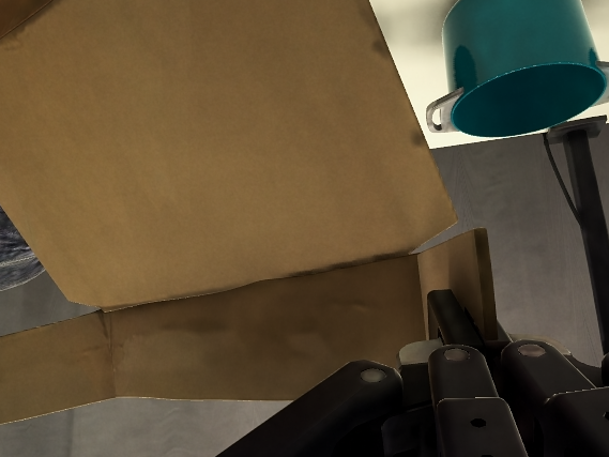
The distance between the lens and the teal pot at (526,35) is 392 millimeters.
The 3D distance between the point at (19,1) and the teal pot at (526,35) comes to 312 millimeters.
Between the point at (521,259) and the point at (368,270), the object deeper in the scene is the point at (521,259).
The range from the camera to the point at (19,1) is 273 millimeters.
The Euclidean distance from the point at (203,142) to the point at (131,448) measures 872 millimeters.
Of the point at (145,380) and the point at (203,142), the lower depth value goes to the point at (203,142).
